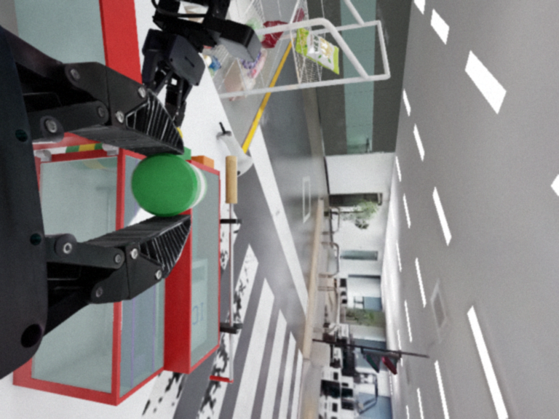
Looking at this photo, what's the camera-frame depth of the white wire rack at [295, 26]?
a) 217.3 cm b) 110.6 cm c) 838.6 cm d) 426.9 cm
b
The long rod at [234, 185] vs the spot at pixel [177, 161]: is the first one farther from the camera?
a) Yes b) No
a
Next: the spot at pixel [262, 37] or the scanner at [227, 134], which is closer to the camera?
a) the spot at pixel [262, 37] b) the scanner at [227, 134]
b
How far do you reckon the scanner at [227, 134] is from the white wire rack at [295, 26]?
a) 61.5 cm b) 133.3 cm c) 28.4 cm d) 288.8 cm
a
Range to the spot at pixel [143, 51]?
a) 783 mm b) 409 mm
b
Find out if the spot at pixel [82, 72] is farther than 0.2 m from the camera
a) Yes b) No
b
